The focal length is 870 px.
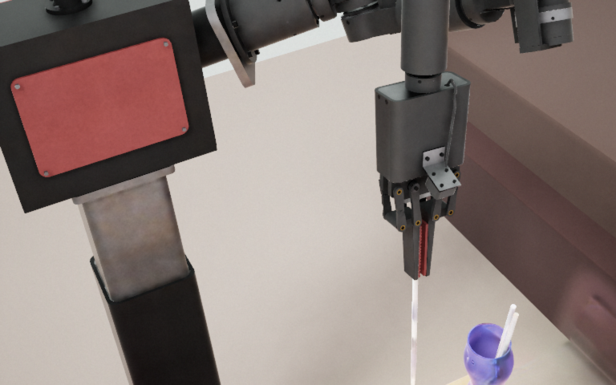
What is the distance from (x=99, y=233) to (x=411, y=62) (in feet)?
2.376

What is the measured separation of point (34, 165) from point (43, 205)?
2.81 inches

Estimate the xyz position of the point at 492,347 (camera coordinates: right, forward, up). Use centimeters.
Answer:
(26.9, 127.1, -22.6)

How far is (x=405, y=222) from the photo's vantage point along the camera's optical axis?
3.091 feet

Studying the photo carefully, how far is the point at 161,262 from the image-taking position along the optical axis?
148.5cm

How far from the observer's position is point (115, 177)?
1352 millimetres

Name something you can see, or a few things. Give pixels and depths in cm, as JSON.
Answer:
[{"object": "white glue stick", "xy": [414, 300], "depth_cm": 102.7}]

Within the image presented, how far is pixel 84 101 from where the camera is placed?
1264 mm

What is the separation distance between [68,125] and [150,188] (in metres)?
0.187

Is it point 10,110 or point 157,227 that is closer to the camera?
point 10,110

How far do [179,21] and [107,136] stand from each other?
0.669 ft

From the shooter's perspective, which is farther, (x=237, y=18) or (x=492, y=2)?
(x=237, y=18)

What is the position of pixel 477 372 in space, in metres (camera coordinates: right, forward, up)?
(0.235, 1.208, -0.249)

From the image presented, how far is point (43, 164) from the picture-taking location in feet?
4.218

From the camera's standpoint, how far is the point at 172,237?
4.823 feet

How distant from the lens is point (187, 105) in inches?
52.93

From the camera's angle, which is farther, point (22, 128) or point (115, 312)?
point (115, 312)

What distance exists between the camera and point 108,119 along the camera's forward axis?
129.5cm
